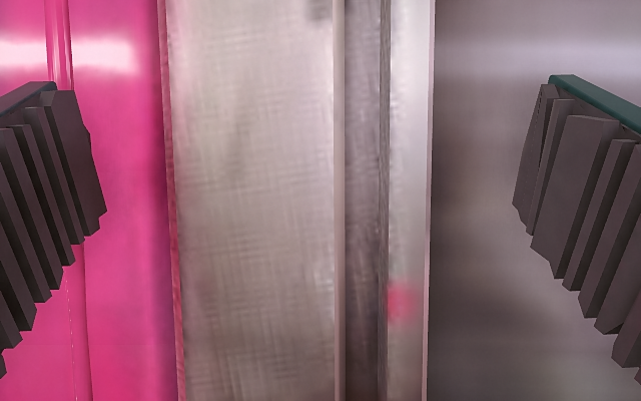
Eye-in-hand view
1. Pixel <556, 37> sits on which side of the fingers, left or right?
Right
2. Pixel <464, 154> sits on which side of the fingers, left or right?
Right
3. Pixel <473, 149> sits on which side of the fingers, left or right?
Right
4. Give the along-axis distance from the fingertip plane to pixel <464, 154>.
19 millimetres
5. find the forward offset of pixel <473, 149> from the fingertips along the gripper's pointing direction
20 millimetres
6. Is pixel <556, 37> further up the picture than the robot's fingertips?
Yes
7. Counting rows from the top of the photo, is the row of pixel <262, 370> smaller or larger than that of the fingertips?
Larger
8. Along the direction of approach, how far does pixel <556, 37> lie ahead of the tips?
28 millimetres
